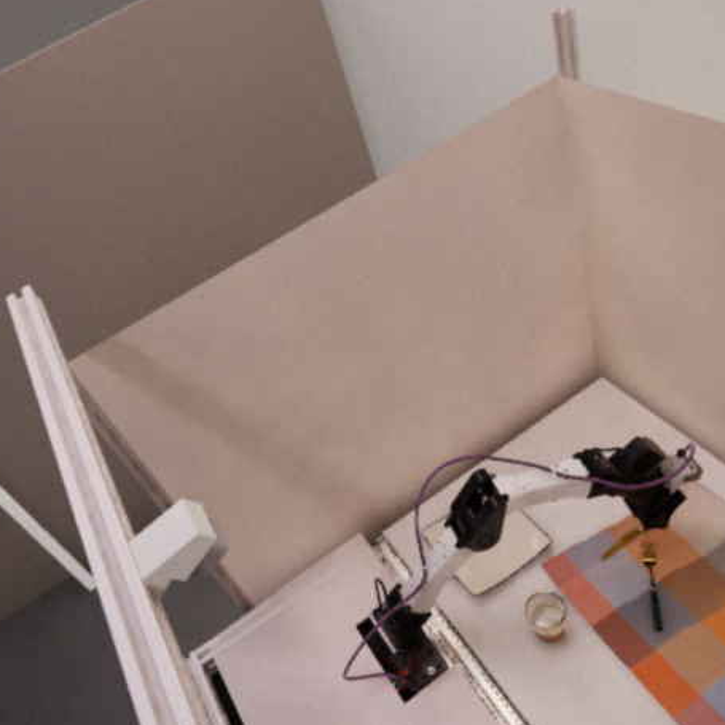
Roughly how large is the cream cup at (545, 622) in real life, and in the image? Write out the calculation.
Real span: about 9.7 cm
Endpoints: (545, 591), (545, 641)
Span in pixels = 641 - 591 = 50 px
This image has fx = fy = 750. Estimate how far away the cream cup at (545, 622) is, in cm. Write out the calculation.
Distance from the camera = focal length * real span / span in pixels = 750 * 9.7 / 50 = 145.5 cm
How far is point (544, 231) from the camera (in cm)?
161.8
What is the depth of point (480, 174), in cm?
145.7
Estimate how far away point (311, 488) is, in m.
1.670
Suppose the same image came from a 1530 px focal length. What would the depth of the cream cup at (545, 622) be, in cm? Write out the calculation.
Distance from the camera = focal length * real span / span in pixels = 1530 * 9.7 / 50 = 296.8 cm
